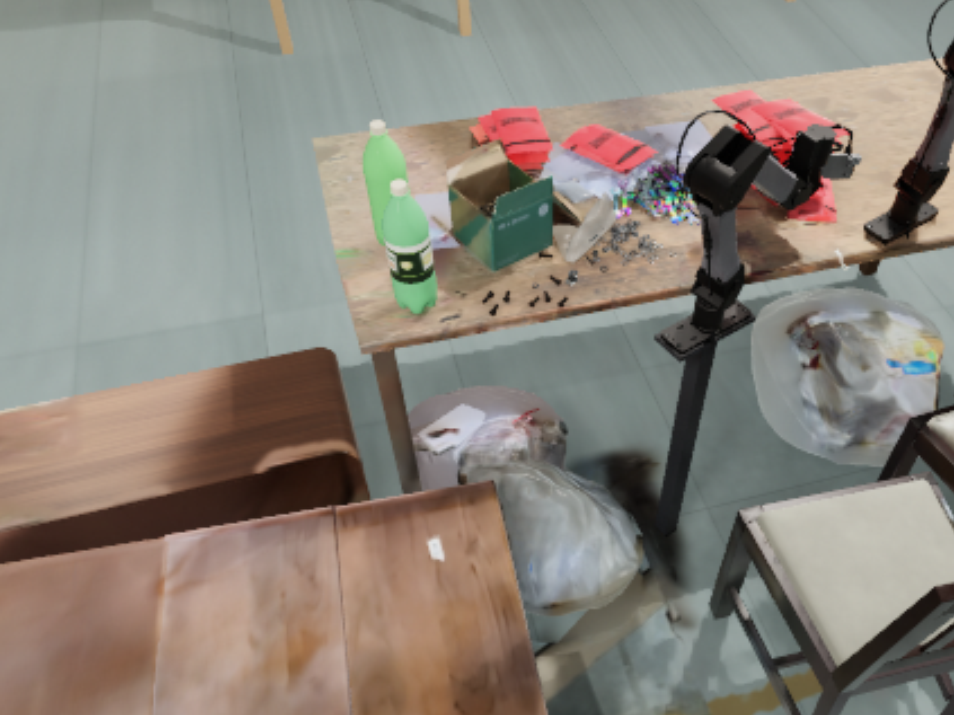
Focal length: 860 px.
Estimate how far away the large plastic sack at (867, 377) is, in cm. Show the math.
Actual span: about 52.0 cm
Opposite edges: (753, 370), (938, 382)
Span in the image = sqrt((938 - 753)^2 + (382 - 370)^2) = 185 px
Distance = focal length * actual span / span in the image = 860 * 52.0 / 185 = 241.7 cm
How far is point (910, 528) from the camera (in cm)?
180.9
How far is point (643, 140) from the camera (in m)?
2.195
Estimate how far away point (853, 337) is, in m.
2.388
